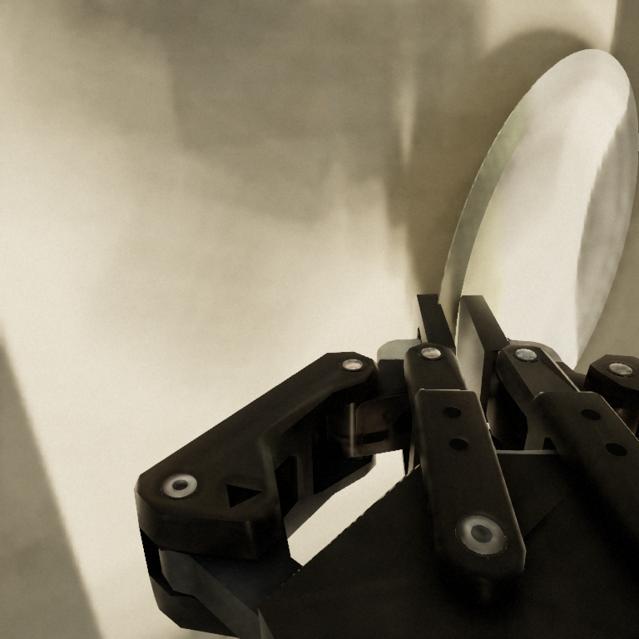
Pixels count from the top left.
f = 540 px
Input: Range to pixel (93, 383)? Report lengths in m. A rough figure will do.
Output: In this image, the depth of pixel (93, 383) is roughly 0.17 metres.
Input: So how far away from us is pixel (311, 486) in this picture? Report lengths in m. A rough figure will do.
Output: Pixel (311, 486) sits 0.11 metres from the camera.
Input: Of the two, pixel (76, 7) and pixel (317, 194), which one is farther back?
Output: Between pixel (76, 7) and pixel (317, 194), the more distant from the lens is pixel (317, 194).
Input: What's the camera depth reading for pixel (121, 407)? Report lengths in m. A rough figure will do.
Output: The distance from the camera to pixel (121, 407) comes out to 0.17 metres.
